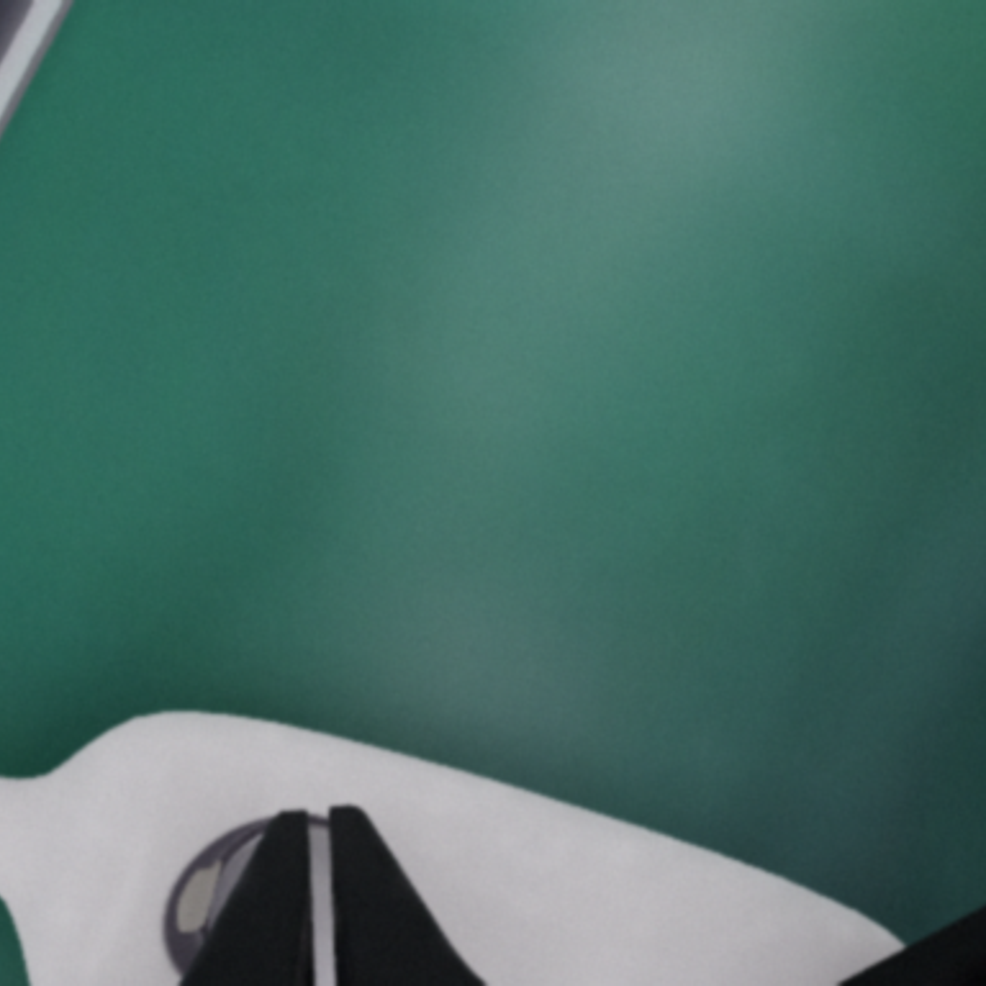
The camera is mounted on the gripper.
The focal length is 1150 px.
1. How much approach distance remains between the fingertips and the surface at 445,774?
1.2 centimetres
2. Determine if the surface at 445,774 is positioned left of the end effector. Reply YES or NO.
NO
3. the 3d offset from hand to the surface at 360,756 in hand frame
0.5 centimetres to the right, 0.2 centimetres up, 1.3 centimetres forward
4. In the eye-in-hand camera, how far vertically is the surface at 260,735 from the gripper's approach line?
0.5 centimetres up
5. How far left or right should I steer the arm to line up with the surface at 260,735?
0.6 centimetres to the left
